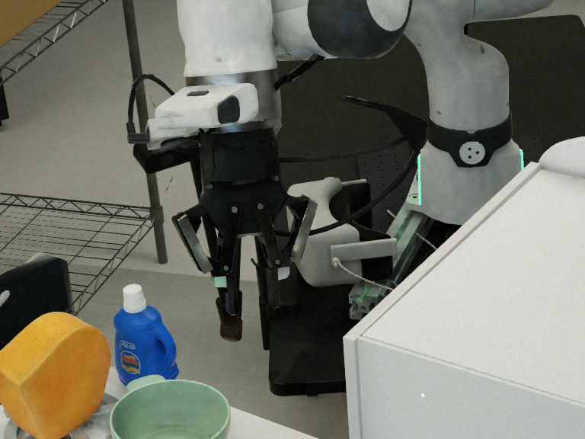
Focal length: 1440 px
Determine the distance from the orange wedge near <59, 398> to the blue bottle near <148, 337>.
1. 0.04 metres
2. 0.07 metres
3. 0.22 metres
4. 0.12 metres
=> 4. 0.12 metres
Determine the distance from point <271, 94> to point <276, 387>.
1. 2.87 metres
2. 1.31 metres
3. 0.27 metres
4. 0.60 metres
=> 4. 0.60 metres
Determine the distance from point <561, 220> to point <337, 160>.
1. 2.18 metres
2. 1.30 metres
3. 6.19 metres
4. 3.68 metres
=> 2. 1.30 metres
